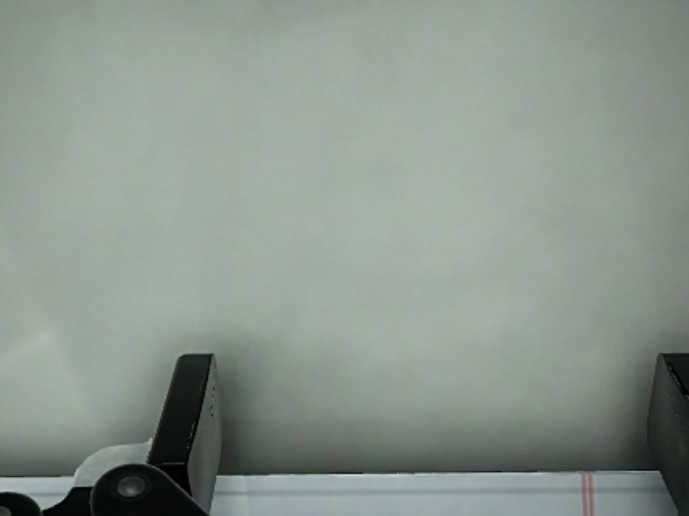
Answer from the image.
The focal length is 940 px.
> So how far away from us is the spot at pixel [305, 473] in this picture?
I'd say 18.9 cm.
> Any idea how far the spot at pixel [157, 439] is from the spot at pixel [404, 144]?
It's about 8.2 cm.
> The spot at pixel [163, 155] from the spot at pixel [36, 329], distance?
Roughly 4.5 cm in a straight line.
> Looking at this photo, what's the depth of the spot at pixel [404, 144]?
Looks like 19.9 cm.
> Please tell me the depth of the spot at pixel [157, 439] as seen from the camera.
Maybe 15.6 cm.
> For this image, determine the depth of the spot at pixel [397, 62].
The camera is 20.2 cm from the spot at pixel [397, 62].
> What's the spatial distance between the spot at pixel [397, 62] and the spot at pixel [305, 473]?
~8.9 cm
